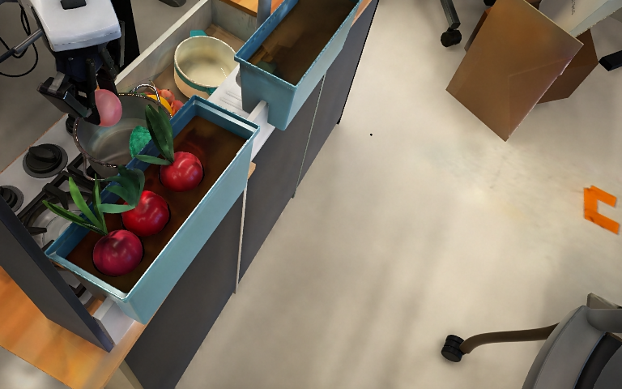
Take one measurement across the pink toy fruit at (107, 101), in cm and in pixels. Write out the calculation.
Physical size ≈ 4.5 cm
Edge pixels: (106, 89), (111, 125)
Apparent size = √((111 - 106)² + (125 - 89)²) = 36 px
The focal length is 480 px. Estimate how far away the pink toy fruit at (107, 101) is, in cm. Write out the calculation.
Depth = focal length · physical size / apparent size = 480 · 4.5 / 36 = 60.0 cm
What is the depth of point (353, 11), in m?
0.754
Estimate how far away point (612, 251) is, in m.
1.522
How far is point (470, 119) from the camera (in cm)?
172.6
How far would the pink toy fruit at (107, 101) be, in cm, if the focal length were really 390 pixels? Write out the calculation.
Depth = focal length · physical size / apparent size = 390 · 4.5 / 36 = 48.8 cm
